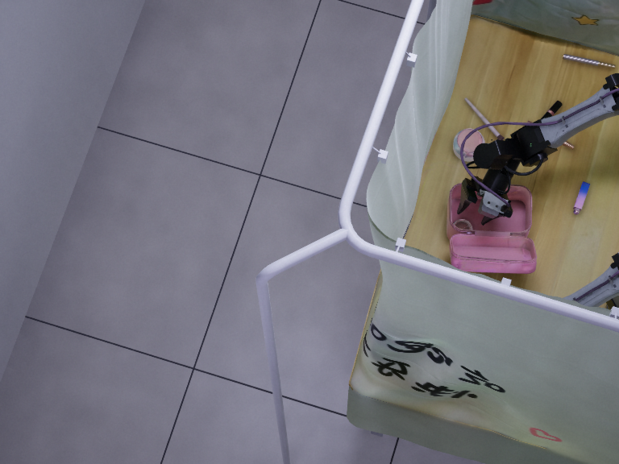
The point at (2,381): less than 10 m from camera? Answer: Yes.
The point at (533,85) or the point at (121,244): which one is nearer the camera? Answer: point at (533,85)
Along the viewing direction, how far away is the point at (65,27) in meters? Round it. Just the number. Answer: 4.0
